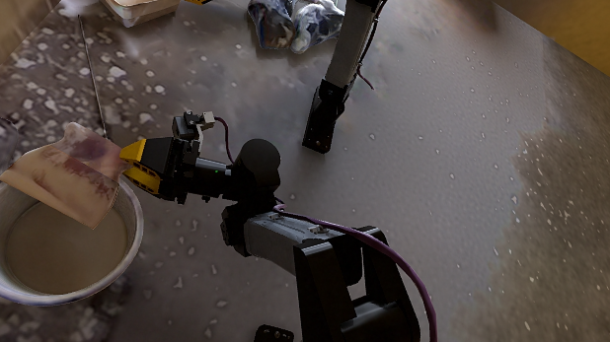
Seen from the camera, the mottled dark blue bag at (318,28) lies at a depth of 0.986 metres.
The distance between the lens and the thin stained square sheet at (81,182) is 0.459 metres.
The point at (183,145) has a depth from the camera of 0.506 metres.
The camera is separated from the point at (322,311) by 0.289 metres.
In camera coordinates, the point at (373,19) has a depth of 0.657 metres.
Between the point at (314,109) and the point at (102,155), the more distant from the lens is the point at (314,109).
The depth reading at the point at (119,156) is 0.473 metres.
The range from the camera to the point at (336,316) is 0.289 metres.
